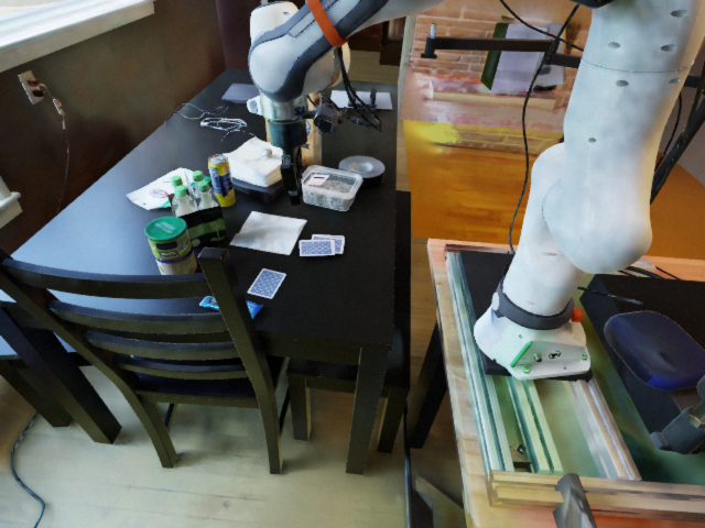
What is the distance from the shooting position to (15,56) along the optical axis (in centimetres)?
148.2

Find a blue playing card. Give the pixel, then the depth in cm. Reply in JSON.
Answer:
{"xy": [262, 287], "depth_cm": 92.3}

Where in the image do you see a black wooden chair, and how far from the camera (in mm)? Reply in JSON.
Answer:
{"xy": [151, 380], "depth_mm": 1048}

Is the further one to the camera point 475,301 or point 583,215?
point 475,301

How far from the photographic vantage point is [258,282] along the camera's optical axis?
3.069 feet

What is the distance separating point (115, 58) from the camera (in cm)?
204.2

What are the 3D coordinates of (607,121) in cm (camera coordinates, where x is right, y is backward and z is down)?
(29.8, -45.3, -16.6)

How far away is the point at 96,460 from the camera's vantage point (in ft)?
4.293

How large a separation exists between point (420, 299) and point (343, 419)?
73.3 centimetres

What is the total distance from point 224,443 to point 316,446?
1.070 ft

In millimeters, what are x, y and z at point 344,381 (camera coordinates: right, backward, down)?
(-23, -1094, 331)

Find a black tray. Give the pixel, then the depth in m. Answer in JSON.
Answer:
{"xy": [273, 190], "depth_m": 1.188}

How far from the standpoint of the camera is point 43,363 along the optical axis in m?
1.020

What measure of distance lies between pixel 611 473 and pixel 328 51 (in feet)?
2.607

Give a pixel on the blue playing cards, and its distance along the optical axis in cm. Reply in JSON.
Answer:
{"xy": [305, 245], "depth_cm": 103.2}

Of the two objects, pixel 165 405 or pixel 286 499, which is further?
pixel 165 405

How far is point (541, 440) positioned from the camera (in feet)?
2.202

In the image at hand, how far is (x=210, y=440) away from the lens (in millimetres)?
1377

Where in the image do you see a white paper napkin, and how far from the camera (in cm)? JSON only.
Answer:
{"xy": [260, 235], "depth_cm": 106.3}

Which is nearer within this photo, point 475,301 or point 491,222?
point 475,301

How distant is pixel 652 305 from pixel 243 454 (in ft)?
4.182

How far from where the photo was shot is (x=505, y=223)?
97.34 inches
